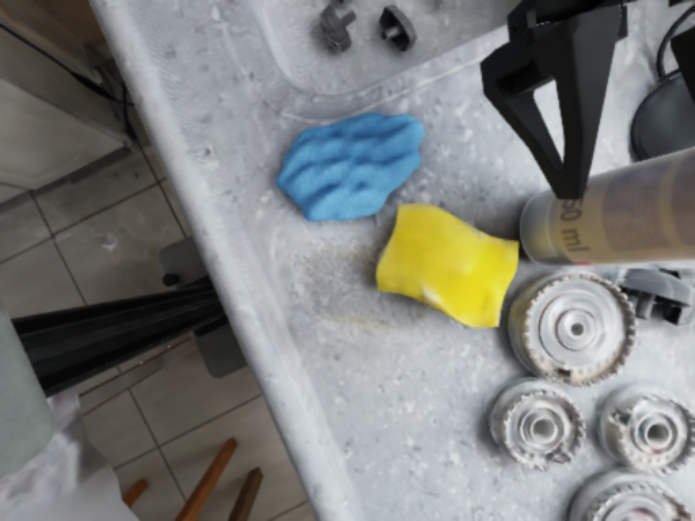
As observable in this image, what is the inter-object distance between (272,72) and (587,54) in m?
0.228

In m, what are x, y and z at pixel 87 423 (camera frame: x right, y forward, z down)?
(-0.988, 1.156, 0.621)

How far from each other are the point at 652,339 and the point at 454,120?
255 mm

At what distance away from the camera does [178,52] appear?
0.838 feet

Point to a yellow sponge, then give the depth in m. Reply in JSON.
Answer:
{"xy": [421, 267], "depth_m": 0.230}

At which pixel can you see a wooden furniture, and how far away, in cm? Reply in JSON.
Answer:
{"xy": [204, 490], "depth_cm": 90.3}

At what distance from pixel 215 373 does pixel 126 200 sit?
0.743 meters

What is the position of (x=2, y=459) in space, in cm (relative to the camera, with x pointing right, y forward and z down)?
(-21.9, 19.2, 12.6)

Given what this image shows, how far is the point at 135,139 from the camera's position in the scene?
1.153 m

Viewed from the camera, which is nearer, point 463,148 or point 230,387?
point 463,148

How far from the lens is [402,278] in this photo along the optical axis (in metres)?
0.234

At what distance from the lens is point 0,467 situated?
19.2cm

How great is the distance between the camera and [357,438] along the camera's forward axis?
0.850 feet

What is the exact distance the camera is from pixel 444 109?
0.259m

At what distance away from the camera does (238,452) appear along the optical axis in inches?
45.84

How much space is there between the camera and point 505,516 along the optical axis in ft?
0.857

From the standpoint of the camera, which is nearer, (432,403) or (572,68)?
(572,68)

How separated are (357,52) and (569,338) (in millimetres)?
371

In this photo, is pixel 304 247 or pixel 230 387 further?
pixel 230 387
